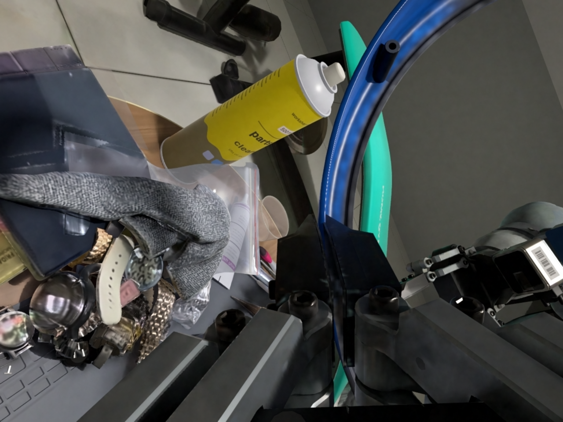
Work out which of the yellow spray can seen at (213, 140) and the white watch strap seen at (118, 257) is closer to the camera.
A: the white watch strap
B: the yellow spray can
A

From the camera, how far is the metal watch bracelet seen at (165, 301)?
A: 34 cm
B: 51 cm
A

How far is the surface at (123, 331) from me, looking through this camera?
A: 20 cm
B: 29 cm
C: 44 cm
B

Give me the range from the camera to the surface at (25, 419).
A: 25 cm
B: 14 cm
A

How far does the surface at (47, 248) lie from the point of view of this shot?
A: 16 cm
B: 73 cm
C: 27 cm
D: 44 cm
C

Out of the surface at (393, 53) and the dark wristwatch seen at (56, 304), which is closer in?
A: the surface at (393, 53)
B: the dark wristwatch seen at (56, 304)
A

